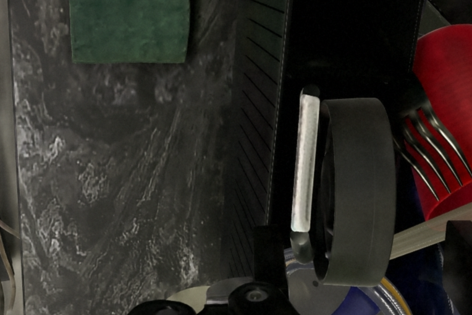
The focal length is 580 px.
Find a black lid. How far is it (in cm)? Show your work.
Position in the image: (359, 240)
Edges: (338, 285), (351, 98)
Size in pixels = √((351 − 338)² + (285 − 98)²) = 187 px
Actual size ≈ 7.4 cm
Depth = focal length × actual size / size in pixels = 580 × 7.4 / 187 = 23.0 cm
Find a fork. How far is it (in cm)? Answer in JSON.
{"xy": [396, 99], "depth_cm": 25.5}
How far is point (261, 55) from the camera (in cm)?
28.4
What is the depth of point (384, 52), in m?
0.271
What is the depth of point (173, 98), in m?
0.401
